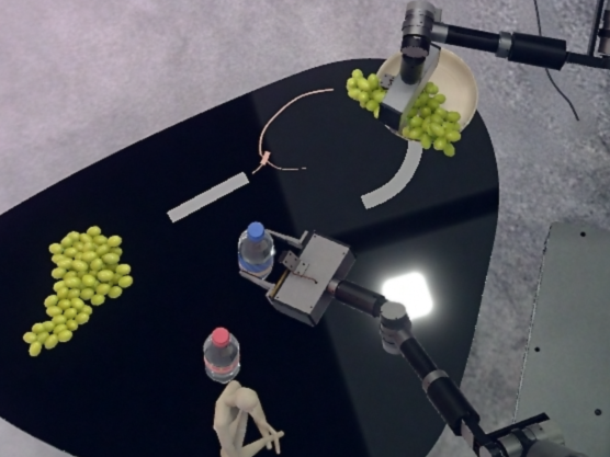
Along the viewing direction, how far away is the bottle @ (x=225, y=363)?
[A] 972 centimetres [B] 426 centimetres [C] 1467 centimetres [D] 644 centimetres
[B] 426 centimetres
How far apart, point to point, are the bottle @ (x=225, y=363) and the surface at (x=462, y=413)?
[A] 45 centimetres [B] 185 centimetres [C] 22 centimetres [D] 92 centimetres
[A] 45 centimetres
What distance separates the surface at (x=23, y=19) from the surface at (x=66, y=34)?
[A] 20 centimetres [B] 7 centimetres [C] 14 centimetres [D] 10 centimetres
[D] 10 centimetres
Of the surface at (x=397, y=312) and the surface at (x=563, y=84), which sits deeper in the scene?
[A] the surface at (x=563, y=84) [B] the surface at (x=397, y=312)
[A] the surface at (x=563, y=84)
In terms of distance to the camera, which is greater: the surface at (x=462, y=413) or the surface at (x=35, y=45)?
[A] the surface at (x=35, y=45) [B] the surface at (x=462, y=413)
[A] the surface at (x=35, y=45)
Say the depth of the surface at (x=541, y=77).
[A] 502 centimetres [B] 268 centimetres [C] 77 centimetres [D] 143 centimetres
[A] 502 centimetres
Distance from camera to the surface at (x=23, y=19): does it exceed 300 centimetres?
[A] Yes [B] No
[A] Yes
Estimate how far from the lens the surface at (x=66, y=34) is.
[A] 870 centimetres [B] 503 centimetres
[B] 503 centimetres
